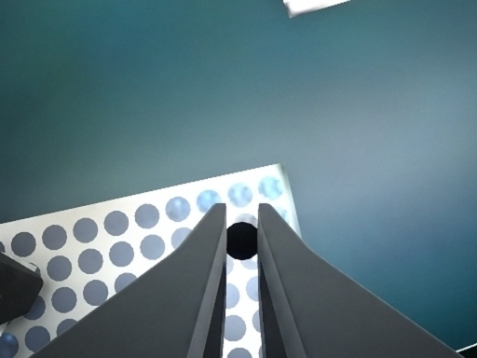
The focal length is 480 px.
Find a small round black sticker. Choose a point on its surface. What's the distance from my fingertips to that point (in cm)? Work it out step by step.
Where the fingertips would meet: at (242, 223), depth ≈ 12.3 cm
Small round black sticker: at (244, 247), depth ≈ 12.4 cm
Forward = object depth - fingertip depth = 12.4 - 12.3 = 0.1 cm
Right of the fingertips ≈ 0.1 cm
Down from the fingertips ≈ 0.6 cm
Straight-line distance = √(forward² + right² + down²) = √(0.1² + 0.1² + 0.6²) = 0.6 cm
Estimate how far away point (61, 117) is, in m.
0.198
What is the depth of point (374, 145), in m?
0.194
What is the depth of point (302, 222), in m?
0.191
